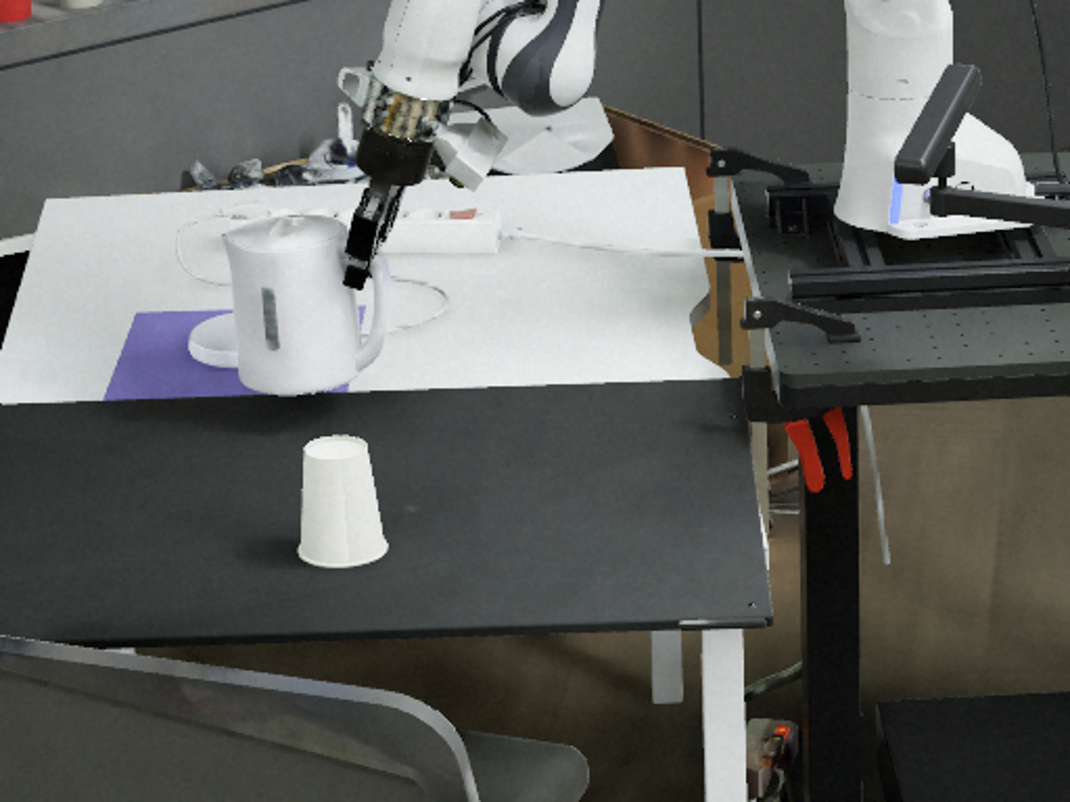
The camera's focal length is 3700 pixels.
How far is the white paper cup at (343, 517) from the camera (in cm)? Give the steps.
Actual span ≈ 12.6 cm
Edge pixels: (343, 437), (343, 567)
Span in pixels = 567 − 437 = 130 px
Depth = focal length × actual span ÷ span in pixels = 3700 × 12.6 ÷ 130 = 358.6 cm
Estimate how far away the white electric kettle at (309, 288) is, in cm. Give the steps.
Actual span ≈ 18.3 cm
Edge pixels: (301, 215), (322, 390)
Span in pixels = √((322 − 301)² + (390 − 215)²) = 176 px
Depth = focal length × actual span ÷ span in pixels = 3700 × 18.3 ÷ 176 = 384.7 cm
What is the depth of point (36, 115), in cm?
524.6
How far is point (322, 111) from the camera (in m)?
5.540
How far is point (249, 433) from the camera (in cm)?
384.2
